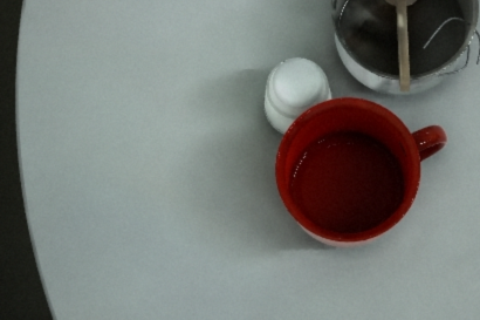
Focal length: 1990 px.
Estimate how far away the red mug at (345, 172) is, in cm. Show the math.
True size: about 9.3 cm
Opposite edges: (310, 235), (383, 107)
Apparent size = sqrt((383 - 310)^2 + (235 - 107)^2) = 147 px
Distance = focal length * true size / apparent size = 1990 * 9.3 / 147 = 125.9 cm
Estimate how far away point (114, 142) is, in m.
1.33
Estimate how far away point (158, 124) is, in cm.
133.1
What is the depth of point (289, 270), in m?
1.31
